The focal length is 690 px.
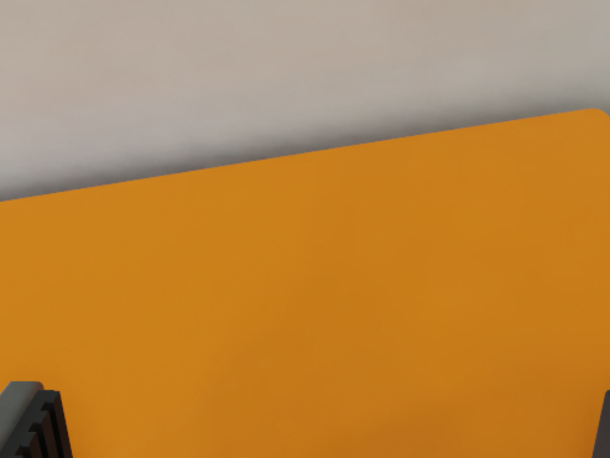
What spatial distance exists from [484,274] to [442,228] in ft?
0.060

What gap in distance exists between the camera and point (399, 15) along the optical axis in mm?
196

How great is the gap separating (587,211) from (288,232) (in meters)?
0.079

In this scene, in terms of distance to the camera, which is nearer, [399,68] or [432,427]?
[432,427]

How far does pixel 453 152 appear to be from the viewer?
20.1 centimetres

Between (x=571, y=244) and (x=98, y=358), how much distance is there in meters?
0.115

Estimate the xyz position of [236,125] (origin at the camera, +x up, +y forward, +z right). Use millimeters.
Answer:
(30, 205, -20)

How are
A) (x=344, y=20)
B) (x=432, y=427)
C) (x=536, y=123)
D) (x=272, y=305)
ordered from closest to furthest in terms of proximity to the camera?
(x=432, y=427)
(x=272, y=305)
(x=344, y=20)
(x=536, y=123)

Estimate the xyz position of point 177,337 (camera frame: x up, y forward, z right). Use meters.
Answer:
(-0.023, 0.149, -0.027)

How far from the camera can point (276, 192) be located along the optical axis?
18.7cm

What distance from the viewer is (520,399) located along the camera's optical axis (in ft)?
0.448

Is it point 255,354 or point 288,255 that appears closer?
point 255,354

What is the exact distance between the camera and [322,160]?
7.79 inches

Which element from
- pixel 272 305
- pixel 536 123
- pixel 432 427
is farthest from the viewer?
pixel 536 123

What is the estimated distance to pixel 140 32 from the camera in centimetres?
17.8

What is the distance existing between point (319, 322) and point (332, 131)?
0.268 feet

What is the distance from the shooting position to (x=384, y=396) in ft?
0.450

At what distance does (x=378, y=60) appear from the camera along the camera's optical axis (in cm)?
20.3

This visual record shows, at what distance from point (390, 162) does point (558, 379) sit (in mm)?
81

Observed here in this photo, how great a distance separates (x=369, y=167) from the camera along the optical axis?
0.641 ft

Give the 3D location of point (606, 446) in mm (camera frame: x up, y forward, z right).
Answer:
(-30, 94, 42)

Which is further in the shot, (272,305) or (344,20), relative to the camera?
(344,20)

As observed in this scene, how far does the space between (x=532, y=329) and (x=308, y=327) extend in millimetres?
49
